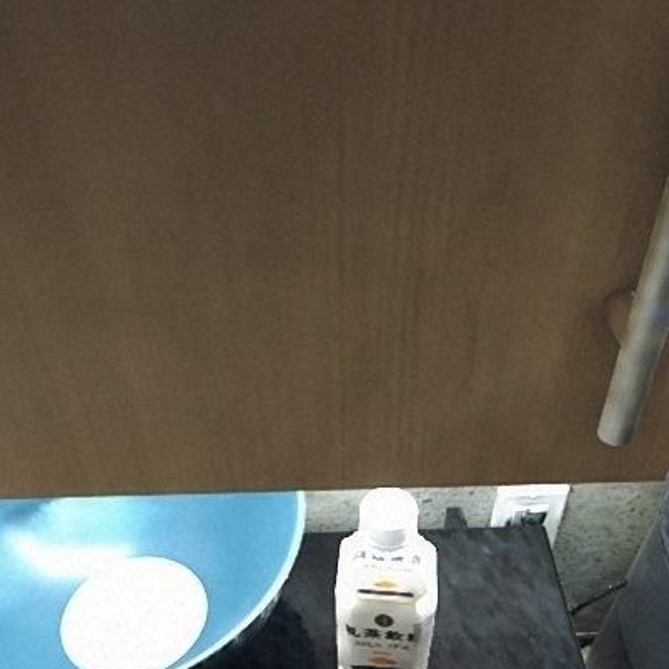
Operator: how far apart the surface at (x=658, y=237) and the surface at (x=616, y=510)
Give it in millimeters. Format: JSON
Robot: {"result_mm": 614}
Operator: Can you tell me whether the surface at (x=29, y=137) or the surface at (x=548, y=476) is closer to the camera? Format: JSON
Robot: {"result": "surface at (x=29, y=137)"}
Operator: distance from camera to the surface at (x=591, y=508)? Give it in millimeters. Format: JSON
Robot: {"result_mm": 750}
